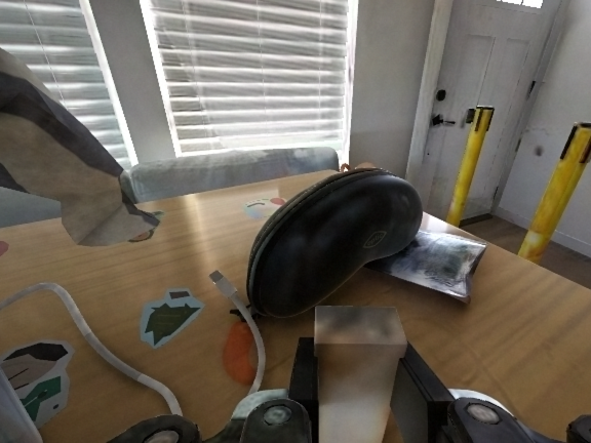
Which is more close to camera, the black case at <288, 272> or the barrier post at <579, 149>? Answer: the black case
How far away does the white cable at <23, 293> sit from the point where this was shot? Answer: 174mm
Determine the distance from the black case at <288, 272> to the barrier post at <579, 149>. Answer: 968mm
